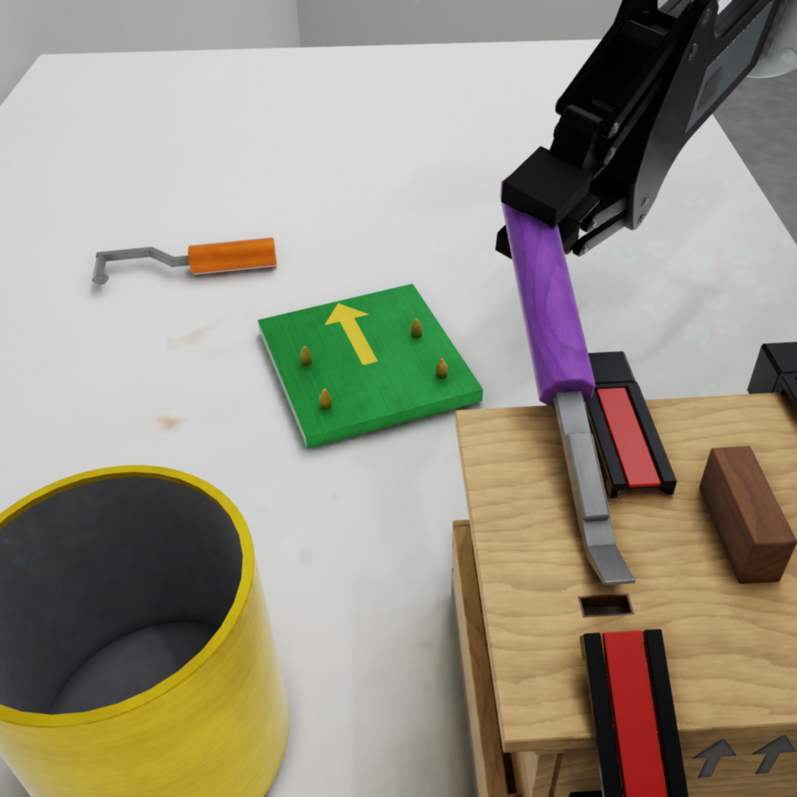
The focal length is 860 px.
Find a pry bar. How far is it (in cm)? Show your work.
Pixel: (568, 368)
Edge pixels: (538, 398), (594, 387)
Apparent size = sqrt((594 - 538)**2 + (398 - 387)**2) = 57 px
Actual size ~ 1.5 cm
Distance from the camera = focal length * actual size / apparent size = 860 * 1.5 / 57 = 22.6 cm
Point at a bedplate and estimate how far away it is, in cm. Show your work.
Pixel: (393, 332)
Edge pixels: (281, 384), (449, 338)
Apparent size = sqrt((449 - 281)**2 + (384 - 338)**2) = 174 px
Actual size ~ 7.9 cm
Distance from the camera = focal length * actual size / apparent size = 860 * 7.9 / 174 = 39.0 cm
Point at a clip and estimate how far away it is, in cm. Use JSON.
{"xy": [644, 749], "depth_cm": 16.8}
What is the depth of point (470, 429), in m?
0.235
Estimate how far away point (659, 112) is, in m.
0.262
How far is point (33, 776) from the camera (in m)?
0.204
